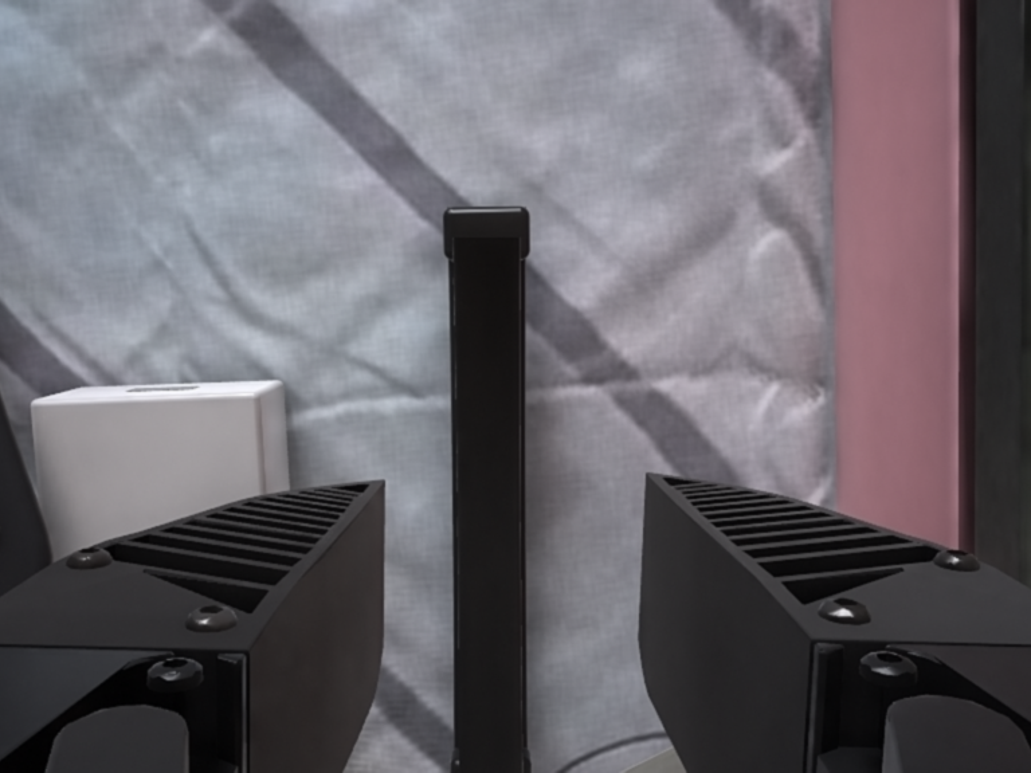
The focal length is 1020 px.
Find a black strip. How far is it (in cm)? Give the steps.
Pixel: (486, 439)
Edge pixels: (452, 489), (526, 489)
Size in pixels = 526 − 452 = 74 px
True size ≈ 1.3 cm
Distance from the camera = focal length × true size ÷ size in pixels = 1020 × 1.3 ÷ 74 = 17.9 cm
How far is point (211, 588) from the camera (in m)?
0.088
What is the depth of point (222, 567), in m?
0.095
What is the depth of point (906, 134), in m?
0.146
